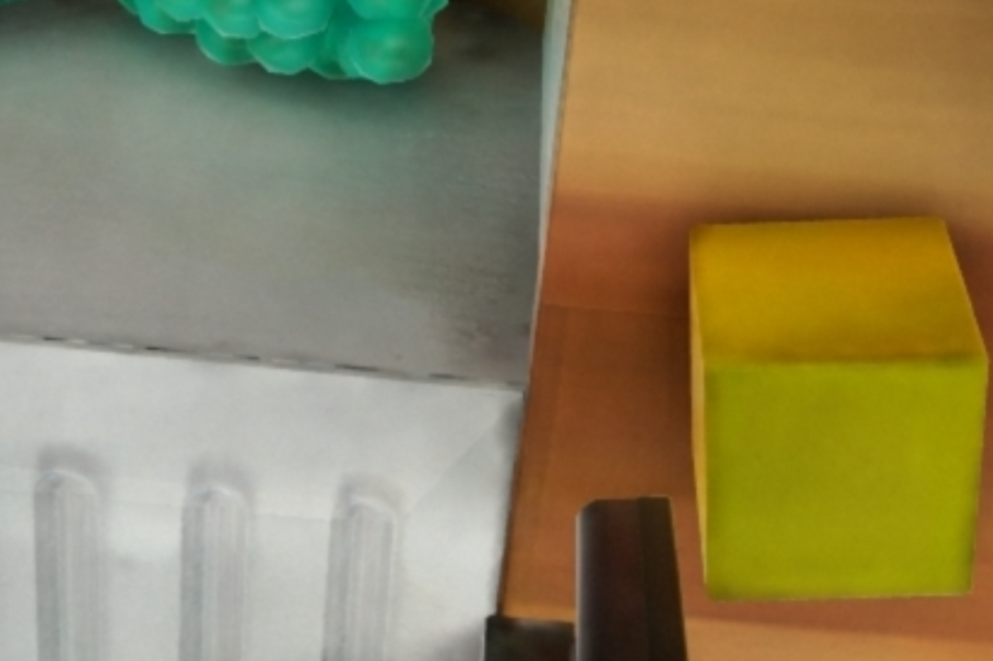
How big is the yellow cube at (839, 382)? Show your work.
Physical size: about 4.1 cm
Edge pixels: (836, 220), (843, 598)
Size in the image = sqrt((843 - 836)^2 + (598 - 220)^2) = 378 px
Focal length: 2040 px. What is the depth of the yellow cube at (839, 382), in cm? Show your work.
Depth = focal length * physical size / size in the image = 2040 * 4.1 / 378 = 22.1 cm
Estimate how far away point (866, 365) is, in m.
0.204
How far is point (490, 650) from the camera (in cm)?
25.5
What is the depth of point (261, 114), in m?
0.293
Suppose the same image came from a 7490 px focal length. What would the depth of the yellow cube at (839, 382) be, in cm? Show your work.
Depth = focal length * physical size / size in the image = 7490 * 4.1 / 378 = 81.2 cm
